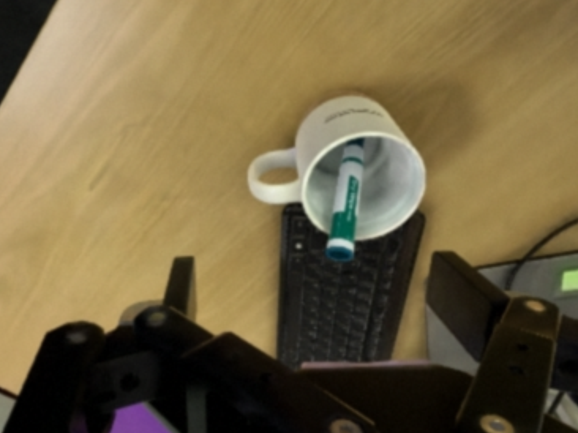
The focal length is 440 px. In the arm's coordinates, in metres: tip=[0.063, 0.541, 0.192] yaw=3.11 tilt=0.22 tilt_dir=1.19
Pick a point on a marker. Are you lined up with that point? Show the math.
Marker: at (348, 173)
Going straight down, the gripper lands at: (279, 83)
Error right in the picture: about 0.052 m
Error up in the picture: about -0.047 m
Picture right, in the arm's axes = (cos(yaw), sin(yaw)) = (cos(3.11), sin(3.11)) = (-1.000, 0.032)
Picture up, in the arm's axes = (-sin(yaw), cos(yaw)) = (-0.032, -1.000)
Move = error right * picture right + error up * picture up = 0.052 * (-1.000, 0.032) + (-0.047) * (-0.032, -1.000) = (-0.050, 0.049) m
Goal = tip + move = (0.063, 0.541) + (-0.050, 0.049) = (0.013, 0.590) m
Length of the move = sqrt((-0.050)^2 + 0.049^2) = 0.070 m
Lined up (within 0.02 m)? 0.070 >= 0.02, so no
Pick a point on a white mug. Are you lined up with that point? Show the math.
White mug: at (329, 127)
Going straight down, the gripper lands at: (279, 83)
Error right in the picture: about 0.032 m
Error up in the picture: about -0.010 m
Picture right, in the arm's axes = (cos(yaw), sin(yaw)) = (cos(3.11), sin(3.11)) = (-1.000, 0.032)
Picture up, in the arm's axes = (-sin(yaw), cos(yaw)) = (-0.032, -1.000)
Move = error right * picture right + error up * picture up = 0.032 * (-1.000, 0.032) + (-0.010) * (-0.032, -1.000) = (-0.032, 0.011) m
Goal = tip + move = (0.063, 0.541) + (-0.032, 0.011) = (0.031, 0.552) m
Length of the move = sqrt((-0.032)^2 + 0.011^2) = 0.034 m
Lined up (within 0.02 m)? 0.034 >= 0.02, so no
